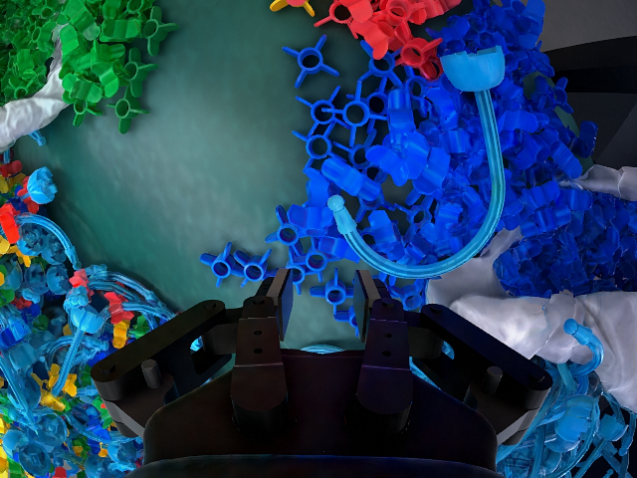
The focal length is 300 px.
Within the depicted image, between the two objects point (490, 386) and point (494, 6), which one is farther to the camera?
point (494, 6)

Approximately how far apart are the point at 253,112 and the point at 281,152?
49 mm

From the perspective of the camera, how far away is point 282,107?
0.845 ft

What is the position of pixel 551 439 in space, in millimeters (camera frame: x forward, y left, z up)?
(186, -239, -205)

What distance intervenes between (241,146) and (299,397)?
255 millimetres

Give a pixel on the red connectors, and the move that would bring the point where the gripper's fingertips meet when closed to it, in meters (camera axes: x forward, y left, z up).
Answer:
(361, 12), offset (0.034, -0.032, 0.206)

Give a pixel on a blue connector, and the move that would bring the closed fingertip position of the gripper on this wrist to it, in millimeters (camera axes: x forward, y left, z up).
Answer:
(215, 265), offset (157, 114, -2)

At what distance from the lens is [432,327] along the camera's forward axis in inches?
3.87

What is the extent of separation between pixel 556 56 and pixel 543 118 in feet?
1.981

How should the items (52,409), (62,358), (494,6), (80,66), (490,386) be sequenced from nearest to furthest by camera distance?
(490,386)
(494,6)
(80,66)
(52,409)
(62,358)

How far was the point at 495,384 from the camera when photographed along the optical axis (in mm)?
66

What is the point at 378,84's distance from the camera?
24.6 cm

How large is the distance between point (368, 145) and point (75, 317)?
36.7 cm

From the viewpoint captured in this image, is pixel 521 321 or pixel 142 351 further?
pixel 521 321

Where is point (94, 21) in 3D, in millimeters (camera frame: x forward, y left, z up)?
(180, 228, 221)

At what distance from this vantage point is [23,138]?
0.264 metres

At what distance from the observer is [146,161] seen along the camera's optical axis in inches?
11.01

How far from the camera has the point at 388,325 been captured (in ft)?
0.285

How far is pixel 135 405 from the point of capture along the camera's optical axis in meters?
0.061

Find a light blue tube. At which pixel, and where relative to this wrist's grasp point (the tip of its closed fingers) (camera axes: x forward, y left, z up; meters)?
[484, 62], offset (-0.007, -0.103, 0.139)

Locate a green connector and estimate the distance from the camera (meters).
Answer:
(135, 53), 0.224 meters
